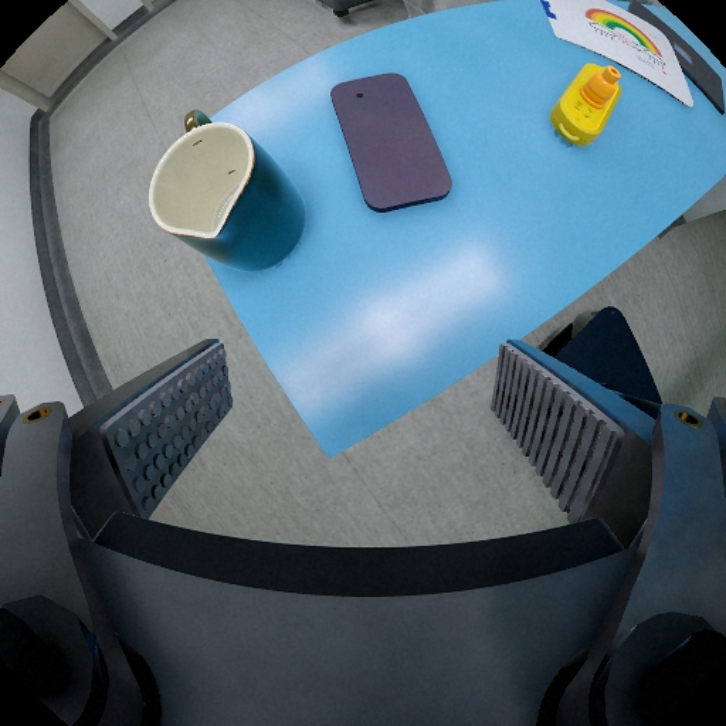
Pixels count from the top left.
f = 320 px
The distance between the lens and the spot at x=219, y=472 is 123.5 cm.
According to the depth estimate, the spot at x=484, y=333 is 27.3 cm from the camera.
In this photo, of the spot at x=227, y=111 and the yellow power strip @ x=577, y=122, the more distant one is the spot at x=227, y=111.
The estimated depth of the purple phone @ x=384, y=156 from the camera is 25.3 cm.
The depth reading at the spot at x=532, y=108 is 24.4 cm.
